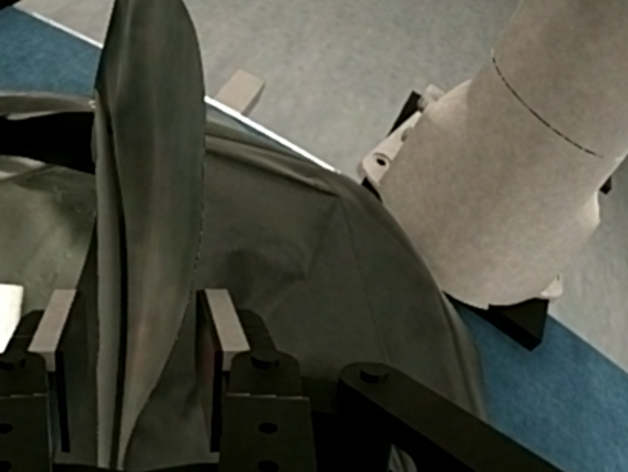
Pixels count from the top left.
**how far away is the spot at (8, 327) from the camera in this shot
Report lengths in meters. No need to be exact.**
about 0.32 meters

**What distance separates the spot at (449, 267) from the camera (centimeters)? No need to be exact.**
about 46 centimeters

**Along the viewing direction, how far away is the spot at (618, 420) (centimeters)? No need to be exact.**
about 48 centimeters

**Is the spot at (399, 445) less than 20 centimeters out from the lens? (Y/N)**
Y

